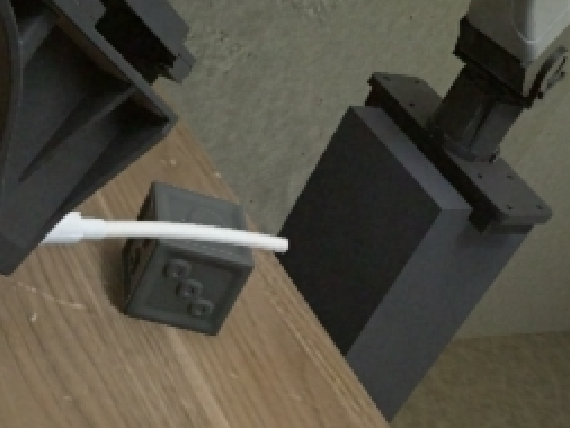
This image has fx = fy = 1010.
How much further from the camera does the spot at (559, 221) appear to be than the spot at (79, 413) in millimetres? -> 1680 mm
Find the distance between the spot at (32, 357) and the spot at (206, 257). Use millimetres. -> 100 mm
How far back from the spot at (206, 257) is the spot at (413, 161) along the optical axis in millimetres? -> 334 mm
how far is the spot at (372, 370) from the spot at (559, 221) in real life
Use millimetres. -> 1316 mm
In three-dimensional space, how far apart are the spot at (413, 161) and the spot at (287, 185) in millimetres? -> 794 mm
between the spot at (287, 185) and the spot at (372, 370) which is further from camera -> the spot at (287, 185)
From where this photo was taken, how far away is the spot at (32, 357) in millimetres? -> 487 mm
